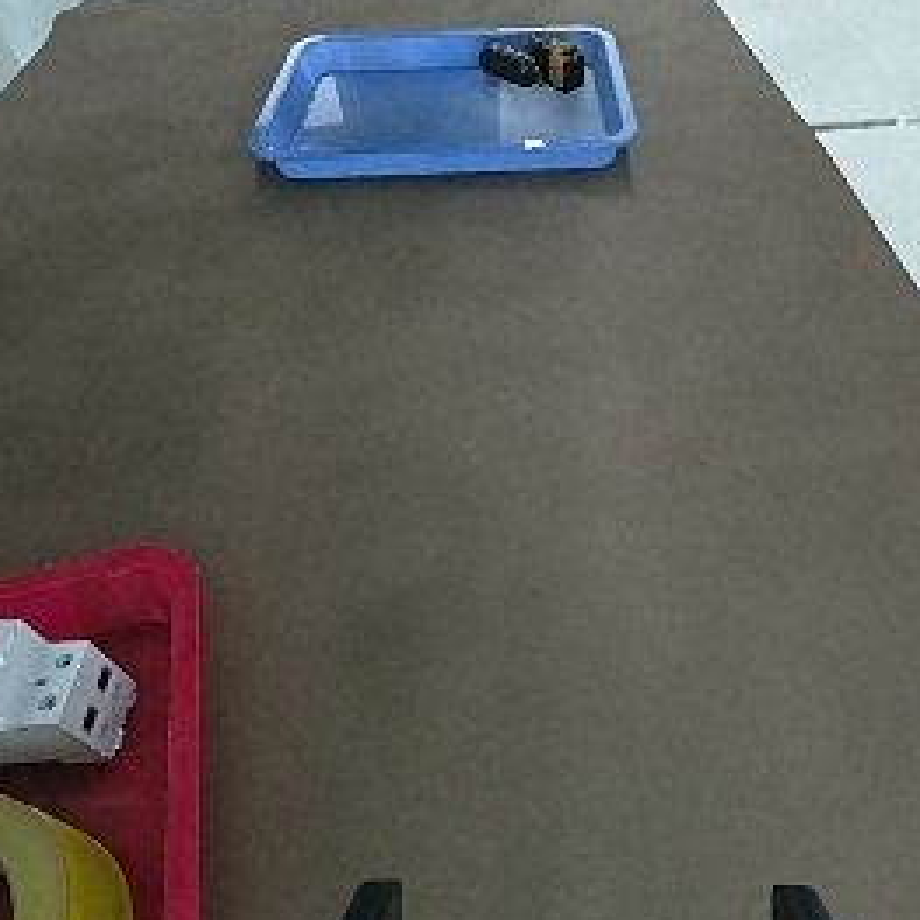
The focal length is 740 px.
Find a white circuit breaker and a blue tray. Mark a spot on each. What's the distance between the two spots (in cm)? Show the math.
White circuit breaker: pixel (8, 669), depth ≈ 29.1 cm
Blue tray: pixel (421, 124), depth ≈ 70.4 cm
Difference in the image plane ≈ 40.1 cm
Depth difference = 70.4 - 29.1 = 41.3 cm
Straight-line distance = sqrt(difference in the image plane^2 + depth difference^2) = sqrt(40.1^2 + 41.3^2) = 57.6 cm
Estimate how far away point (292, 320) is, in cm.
53.0
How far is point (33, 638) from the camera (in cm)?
30.6
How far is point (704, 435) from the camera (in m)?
0.452
